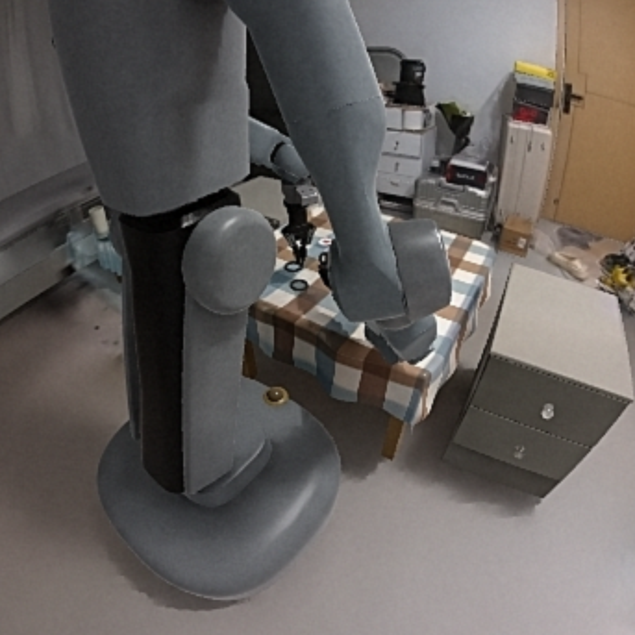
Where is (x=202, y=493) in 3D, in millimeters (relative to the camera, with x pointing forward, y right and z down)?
(635, -217, 348)

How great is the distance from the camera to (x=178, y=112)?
12.74 inches

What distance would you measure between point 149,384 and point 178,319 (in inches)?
6.56

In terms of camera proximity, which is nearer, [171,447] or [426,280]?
[426,280]

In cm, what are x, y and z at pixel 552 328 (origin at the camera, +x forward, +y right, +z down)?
(76.0, 56.9, 3.9)

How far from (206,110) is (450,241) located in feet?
3.40

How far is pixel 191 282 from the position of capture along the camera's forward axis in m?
0.42

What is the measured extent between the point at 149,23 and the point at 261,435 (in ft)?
2.40

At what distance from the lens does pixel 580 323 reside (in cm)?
76.8

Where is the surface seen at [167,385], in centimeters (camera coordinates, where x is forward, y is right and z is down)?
(53.2, -23.2, 11.1)

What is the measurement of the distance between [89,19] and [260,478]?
2.702 feet

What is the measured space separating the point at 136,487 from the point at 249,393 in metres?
0.38

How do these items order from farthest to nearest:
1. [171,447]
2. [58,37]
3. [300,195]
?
[300,195]
[171,447]
[58,37]

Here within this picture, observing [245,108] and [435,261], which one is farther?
[245,108]

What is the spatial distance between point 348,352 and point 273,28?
67.4cm

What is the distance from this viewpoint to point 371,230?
289 mm

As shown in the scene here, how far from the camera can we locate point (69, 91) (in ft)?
0.97

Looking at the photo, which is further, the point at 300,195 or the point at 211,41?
the point at 300,195

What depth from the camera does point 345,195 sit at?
0.28m

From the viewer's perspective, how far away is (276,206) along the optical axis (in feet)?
4.43

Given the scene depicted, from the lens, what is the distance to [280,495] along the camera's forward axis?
0.71 meters

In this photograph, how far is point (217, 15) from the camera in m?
0.28

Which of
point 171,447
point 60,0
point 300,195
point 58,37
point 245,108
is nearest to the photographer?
point 60,0
